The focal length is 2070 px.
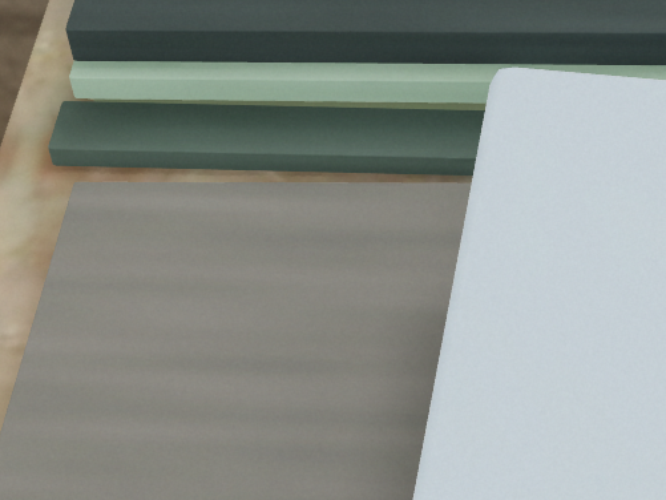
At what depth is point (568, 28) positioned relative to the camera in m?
0.599

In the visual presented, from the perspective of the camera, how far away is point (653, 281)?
1.570 ft

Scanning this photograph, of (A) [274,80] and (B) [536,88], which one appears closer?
(B) [536,88]

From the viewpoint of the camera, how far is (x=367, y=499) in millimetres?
542

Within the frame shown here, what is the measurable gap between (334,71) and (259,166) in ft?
0.131

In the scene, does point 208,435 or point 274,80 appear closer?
point 208,435

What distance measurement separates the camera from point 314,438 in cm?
55.8

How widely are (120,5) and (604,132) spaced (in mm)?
179

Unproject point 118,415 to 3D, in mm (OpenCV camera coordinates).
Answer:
(-59, 46, 570)

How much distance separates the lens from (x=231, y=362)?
22.81 inches

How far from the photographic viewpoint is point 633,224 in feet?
1.614

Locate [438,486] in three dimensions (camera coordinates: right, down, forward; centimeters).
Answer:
(2.3, 5.1, 44.9)

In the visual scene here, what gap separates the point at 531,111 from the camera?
525 mm

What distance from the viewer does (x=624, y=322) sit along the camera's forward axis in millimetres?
472

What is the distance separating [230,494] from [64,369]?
6.8 centimetres

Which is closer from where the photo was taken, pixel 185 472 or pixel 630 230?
pixel 630 230

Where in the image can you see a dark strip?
(205, 128)

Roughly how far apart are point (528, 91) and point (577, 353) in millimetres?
90
